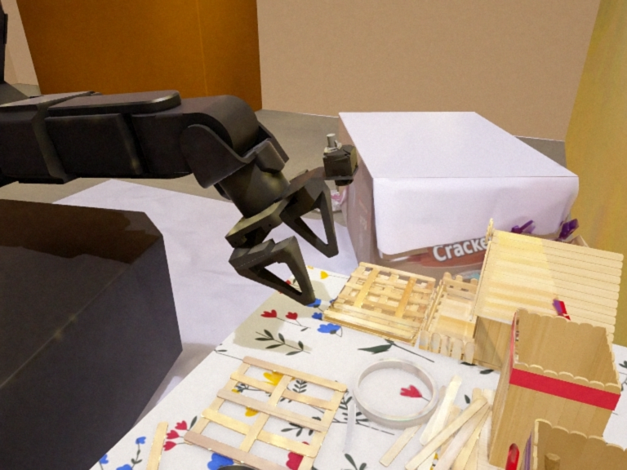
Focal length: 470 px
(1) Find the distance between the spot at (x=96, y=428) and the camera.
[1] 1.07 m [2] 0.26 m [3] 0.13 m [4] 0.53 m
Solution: [4]
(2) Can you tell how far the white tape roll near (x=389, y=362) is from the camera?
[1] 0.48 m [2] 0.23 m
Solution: [1]
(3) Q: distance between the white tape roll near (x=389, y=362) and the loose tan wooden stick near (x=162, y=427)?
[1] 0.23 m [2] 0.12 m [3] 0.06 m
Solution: [1]
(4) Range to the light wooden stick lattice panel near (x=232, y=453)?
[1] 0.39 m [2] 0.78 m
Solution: [1]
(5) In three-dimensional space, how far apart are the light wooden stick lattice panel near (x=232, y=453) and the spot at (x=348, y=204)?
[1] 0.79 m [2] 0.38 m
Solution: [1]
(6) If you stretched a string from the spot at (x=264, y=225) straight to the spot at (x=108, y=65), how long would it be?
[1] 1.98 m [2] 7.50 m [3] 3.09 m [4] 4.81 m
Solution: [1]
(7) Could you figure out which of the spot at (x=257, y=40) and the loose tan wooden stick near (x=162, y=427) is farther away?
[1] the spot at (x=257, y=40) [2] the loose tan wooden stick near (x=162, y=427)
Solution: [1]
